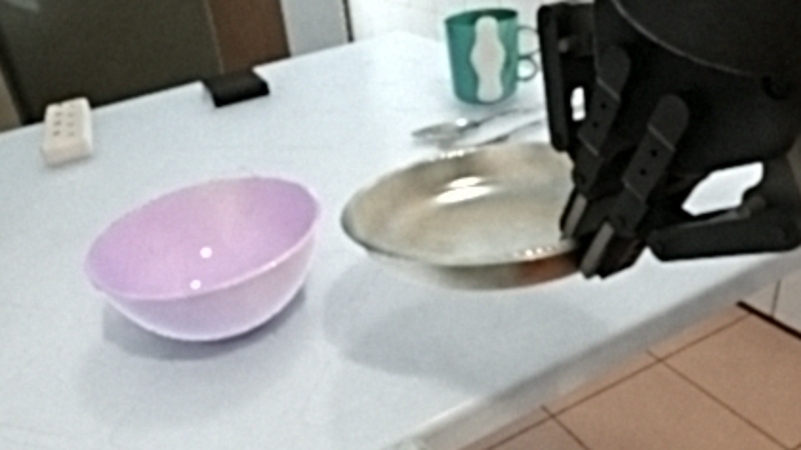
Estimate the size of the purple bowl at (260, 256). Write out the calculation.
True span ≈ 12.7 cm
Opposite edges: (107, 299), (318, 228)
Span in pixels = √((318 − 107)² + (299 − 228)²) = 223 px
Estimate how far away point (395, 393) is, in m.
0.36
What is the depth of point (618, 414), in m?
1.30
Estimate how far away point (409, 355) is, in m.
0.39
